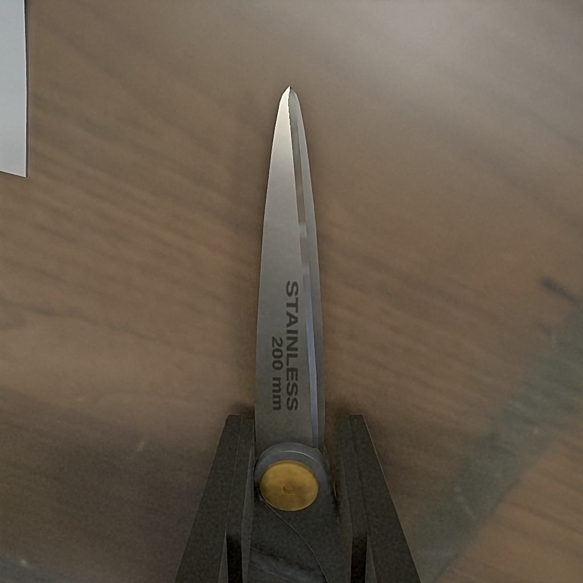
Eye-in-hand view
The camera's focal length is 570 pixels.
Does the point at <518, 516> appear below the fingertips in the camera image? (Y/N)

Y

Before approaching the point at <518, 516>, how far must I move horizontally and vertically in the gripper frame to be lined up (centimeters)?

7.0 cm right / 3.3 cm down

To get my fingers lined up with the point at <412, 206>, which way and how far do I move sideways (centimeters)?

3.0 cm right

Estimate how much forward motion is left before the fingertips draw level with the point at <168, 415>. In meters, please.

0.013 m

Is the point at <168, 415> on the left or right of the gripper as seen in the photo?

left

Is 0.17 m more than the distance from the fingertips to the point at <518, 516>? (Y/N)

Y

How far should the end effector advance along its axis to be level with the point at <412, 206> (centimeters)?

1.3 cm

